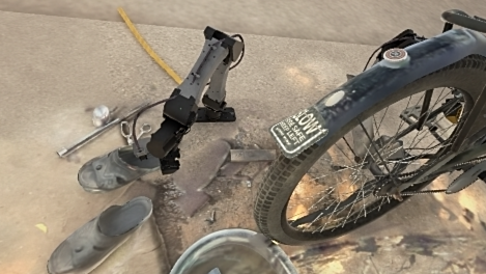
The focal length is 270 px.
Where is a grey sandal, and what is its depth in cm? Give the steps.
Position in the image: (107, 224)
Edge pixels: (87, 222), (111, 252)
Size in the image = √((111 - 87)² + (252 - 222)²) = 38 px
Actual size ≈ 10.7 cm
Depth = focal length × actual size / size in the image = 270 × 10.7 / 38 = 76.0 cm
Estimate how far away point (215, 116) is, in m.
1.09
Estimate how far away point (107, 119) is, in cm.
98.5
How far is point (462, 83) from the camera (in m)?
0.55
